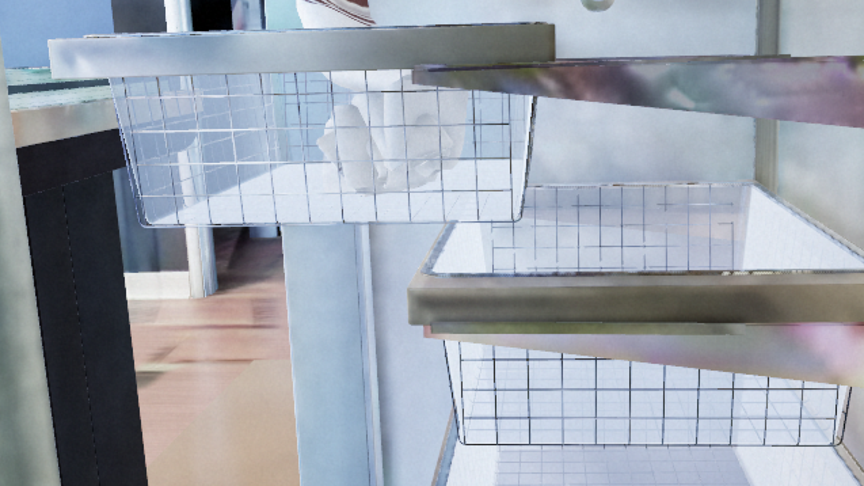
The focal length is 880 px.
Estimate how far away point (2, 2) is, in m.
0.92
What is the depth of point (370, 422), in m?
1.44
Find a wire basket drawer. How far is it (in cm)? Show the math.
Pixel: (194, 132)
Edge pixels: (120, 133), (535, 121)
Size in pixels = sqrt((535 - 120)^2 + (133 - 121)^2) = 415 px
Physical size: about 38.7 cm
Distance = focal length * physical size / size in pixels = 880 * 38.7 / 415 = 82.1 cm
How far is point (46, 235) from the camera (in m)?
1.05
